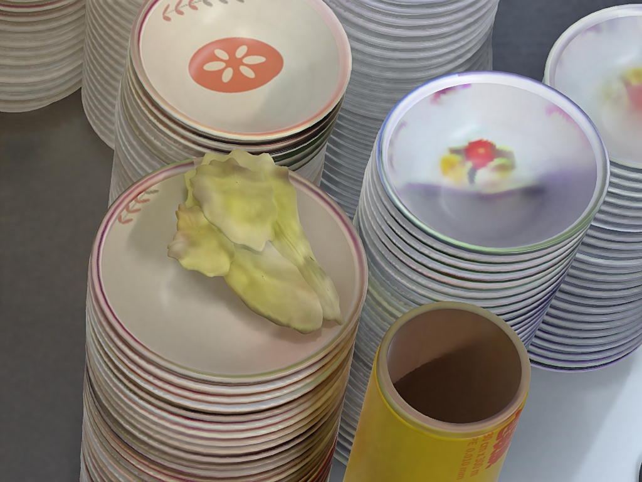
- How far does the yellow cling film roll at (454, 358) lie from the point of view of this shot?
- 4.7 ft
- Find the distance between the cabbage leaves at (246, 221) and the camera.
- 4.7 ft
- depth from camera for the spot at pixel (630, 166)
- 4.9 ft
